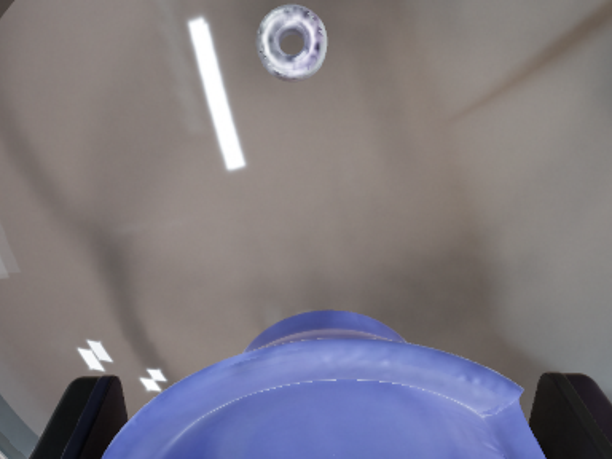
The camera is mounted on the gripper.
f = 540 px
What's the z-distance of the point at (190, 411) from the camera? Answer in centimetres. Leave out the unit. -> 5.7
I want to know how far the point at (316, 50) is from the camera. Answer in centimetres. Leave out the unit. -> 7.5
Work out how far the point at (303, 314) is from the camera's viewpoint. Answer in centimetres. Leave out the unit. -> 8.5
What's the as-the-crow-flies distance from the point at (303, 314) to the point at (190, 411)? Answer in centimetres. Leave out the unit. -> 3.1
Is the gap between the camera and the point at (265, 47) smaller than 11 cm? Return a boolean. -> True
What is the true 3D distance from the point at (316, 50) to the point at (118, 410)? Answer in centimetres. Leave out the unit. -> 5.8
